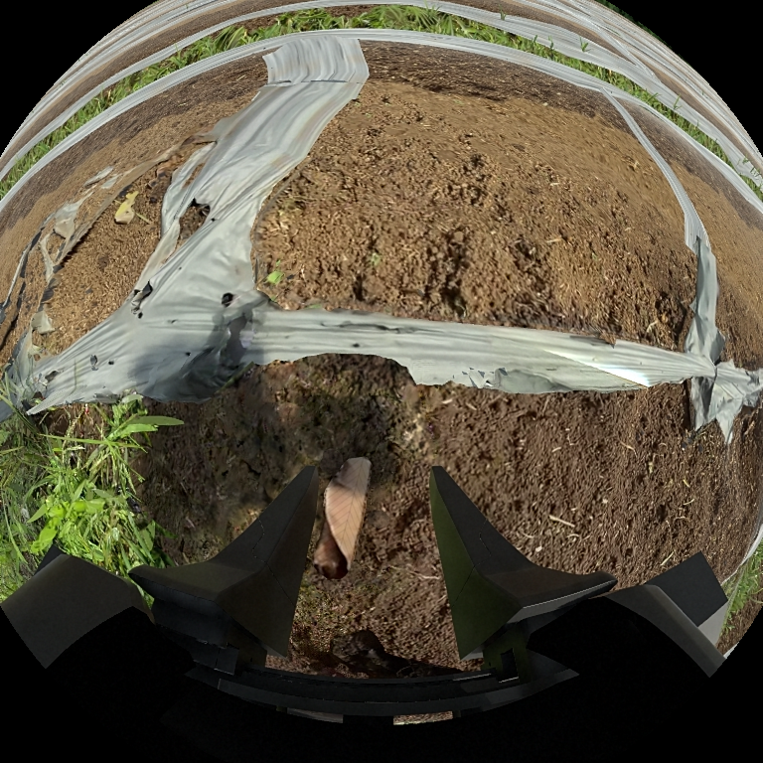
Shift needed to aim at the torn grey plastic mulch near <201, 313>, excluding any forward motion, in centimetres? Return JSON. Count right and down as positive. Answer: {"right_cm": -12.3, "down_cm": -4.4}
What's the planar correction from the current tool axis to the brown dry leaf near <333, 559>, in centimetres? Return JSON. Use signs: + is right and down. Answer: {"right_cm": -3.1, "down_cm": 10.9}
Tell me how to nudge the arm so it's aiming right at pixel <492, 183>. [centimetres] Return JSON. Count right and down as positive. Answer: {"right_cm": 10.8, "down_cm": -14.4}
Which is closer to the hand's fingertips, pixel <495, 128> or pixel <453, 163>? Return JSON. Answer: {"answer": "pixel <453, 163>"}
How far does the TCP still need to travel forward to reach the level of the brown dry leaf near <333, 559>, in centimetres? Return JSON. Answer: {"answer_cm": 1.8}
